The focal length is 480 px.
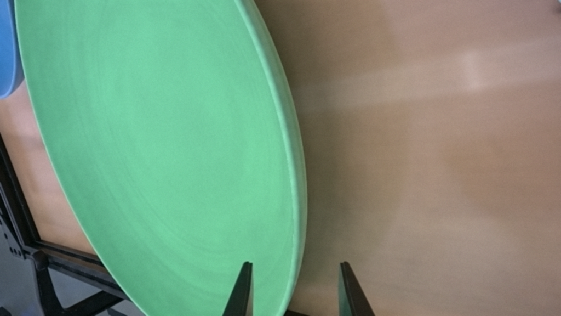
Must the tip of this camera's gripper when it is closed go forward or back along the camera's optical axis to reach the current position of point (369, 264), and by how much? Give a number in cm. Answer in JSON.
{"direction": "forward", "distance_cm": 5.2}

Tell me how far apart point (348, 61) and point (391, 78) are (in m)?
0.02

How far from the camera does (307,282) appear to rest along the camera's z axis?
0.809ft

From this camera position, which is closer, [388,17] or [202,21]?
[388,17]

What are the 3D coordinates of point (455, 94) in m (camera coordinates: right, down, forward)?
(0.057, -0.021, 0.158)

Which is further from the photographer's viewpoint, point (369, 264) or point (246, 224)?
point (246, 224)

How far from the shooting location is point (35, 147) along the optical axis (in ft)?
1.63

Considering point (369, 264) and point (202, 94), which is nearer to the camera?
point (369, 264)

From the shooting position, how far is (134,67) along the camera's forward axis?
29.5 cm

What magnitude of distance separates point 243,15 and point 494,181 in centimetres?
9.9

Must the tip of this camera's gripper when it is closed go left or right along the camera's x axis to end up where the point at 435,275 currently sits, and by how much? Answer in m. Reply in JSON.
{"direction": "right", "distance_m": 0.055}

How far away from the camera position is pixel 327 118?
20.1 cm

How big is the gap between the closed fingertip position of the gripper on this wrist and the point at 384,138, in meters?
0.06

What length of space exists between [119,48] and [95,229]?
135 mm

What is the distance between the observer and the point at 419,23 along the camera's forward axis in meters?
0.16

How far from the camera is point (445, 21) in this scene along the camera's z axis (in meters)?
0.15

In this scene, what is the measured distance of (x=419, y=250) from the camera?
189 mm

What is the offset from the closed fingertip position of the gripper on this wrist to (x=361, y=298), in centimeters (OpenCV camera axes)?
(1.8, 0.2, -2.0)

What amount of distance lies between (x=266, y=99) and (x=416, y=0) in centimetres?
7.7

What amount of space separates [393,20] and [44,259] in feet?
1.60

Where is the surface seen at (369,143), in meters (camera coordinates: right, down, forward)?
(0.035, -0.006, 0.190)

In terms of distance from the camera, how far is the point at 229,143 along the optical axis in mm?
250

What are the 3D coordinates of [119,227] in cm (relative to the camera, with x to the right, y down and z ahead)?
(-11.6, 5.0, 34.8)

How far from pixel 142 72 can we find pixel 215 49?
77 millimetres

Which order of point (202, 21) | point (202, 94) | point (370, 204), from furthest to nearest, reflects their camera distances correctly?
point (202, 94), point (202, 21), point (370, 204)

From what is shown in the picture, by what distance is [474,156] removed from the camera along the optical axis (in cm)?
16.0

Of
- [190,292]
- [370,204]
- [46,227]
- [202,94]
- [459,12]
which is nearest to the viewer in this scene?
[459,12]
